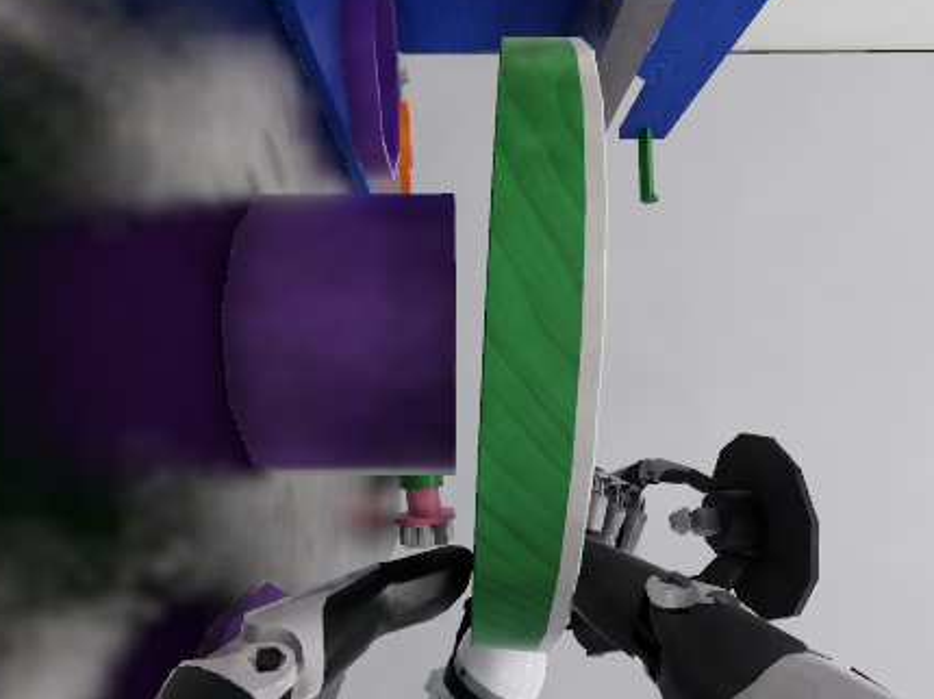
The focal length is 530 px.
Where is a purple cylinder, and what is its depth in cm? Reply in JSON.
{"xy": [339, 322], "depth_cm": 10.4}
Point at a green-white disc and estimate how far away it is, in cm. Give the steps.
Pixel: (513, 593)
Edge pixels: (527, 650), (559, 37)
Size in pixels = sqrt((559 - 527)**2 + (650 - 37)**2) = 614 px
True size ~ 10.5 cm
Distance from the camera = focal length * true size / size in pixels = 530 * 10.5 / 614 = 9.1 cm
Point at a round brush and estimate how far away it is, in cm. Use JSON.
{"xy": [422, 513], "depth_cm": 37.9}
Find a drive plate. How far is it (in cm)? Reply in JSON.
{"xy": [780, 567], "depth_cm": 25.3}
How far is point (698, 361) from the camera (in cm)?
85.7
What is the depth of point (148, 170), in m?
0.081
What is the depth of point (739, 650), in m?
0.071
